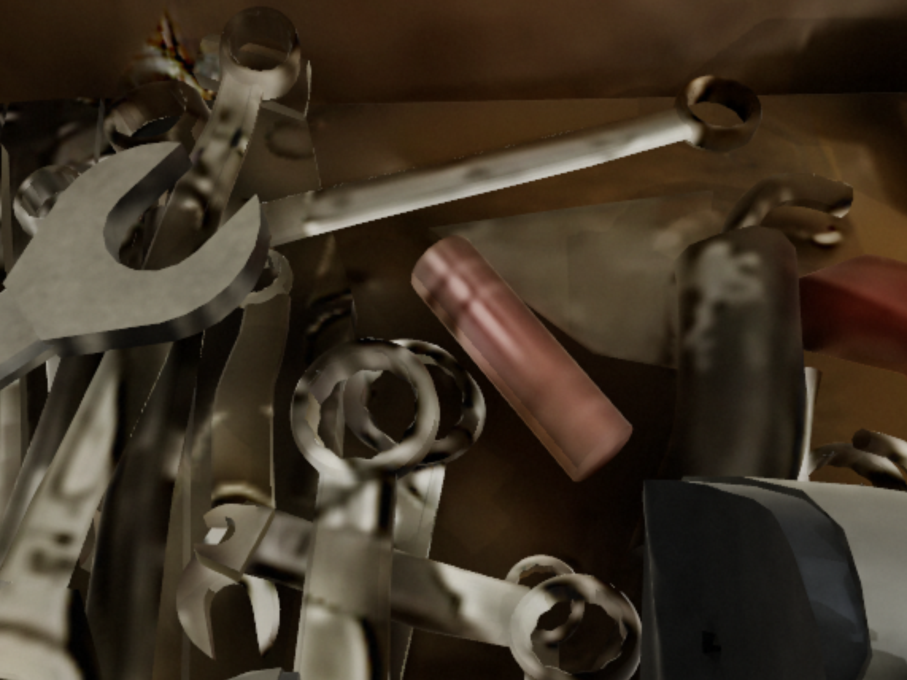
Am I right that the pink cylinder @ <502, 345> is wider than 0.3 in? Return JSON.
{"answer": true}

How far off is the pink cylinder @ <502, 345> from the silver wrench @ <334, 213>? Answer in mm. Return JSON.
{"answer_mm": 65}

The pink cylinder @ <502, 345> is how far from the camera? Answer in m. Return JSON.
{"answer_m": 0.189}

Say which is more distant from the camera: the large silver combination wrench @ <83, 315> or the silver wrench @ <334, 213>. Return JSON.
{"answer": "silver wrench"}

